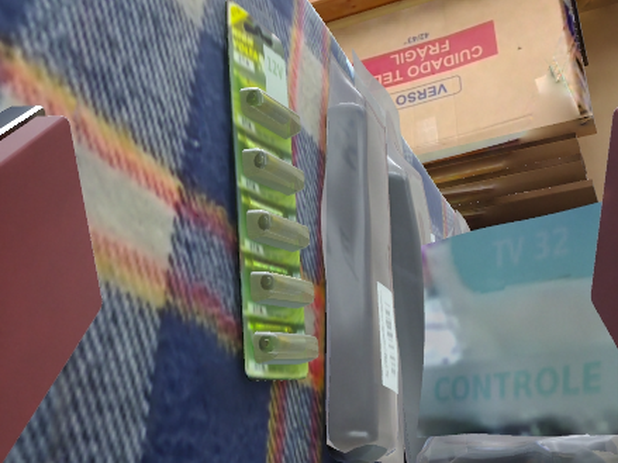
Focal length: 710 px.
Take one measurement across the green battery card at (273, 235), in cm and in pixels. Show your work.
Real span ≈ 15.1 cm
Edges: (263, 26), (281, 379)
Span in pixels = sqrt((281 - 263)^2 + (379 - 26)^2) = 353 px
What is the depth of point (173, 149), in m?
0.238
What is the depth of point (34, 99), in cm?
18.4
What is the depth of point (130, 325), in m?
0.201
